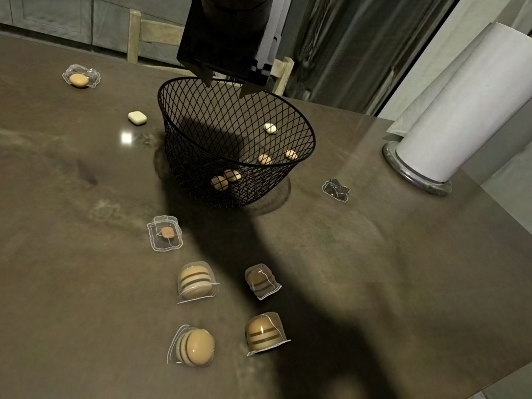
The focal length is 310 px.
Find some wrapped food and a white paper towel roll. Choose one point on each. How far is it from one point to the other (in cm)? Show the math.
Wrapped food: pixel (196, 282), depth ≈ 27.6 cm
White paper towel roll: pixel (485, 91), depth ≈ 55.0 cm
Gap across the image ≈ 52.9 cm
Depth gap = 55.0 − 27.6 = 27.4 cm
Distance = √(gap across the image² + depth gap²) = √(52.9² + 27.4²) = 59.6 cm
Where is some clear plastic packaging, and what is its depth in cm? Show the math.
Position in the image: (171, 234)
Edges: (161, 215), (169, 250)
Span in the image = √((169 − 161)² + (250 − 215)²) = 36 px
True span ≈ 3.8 cm
Distance from the camera = focal length × true span ÷ span in the image = 310 × 3.8 ÷ 36 = 32.7 cm
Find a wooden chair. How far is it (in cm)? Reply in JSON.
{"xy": [146, 29], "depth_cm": 70.7}
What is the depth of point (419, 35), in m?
0.839
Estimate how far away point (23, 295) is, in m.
0.244
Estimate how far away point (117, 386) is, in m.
0.227
